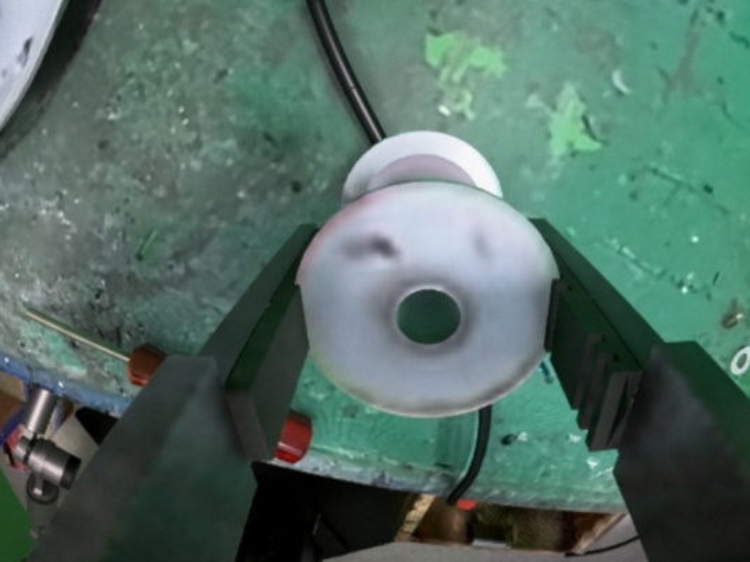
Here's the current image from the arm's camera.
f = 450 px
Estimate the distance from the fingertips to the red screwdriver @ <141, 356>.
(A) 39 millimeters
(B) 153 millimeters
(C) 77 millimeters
B
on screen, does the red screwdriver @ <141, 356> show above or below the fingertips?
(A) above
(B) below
B
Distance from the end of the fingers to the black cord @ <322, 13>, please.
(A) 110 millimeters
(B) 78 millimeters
A
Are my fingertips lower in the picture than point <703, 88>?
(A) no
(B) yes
B
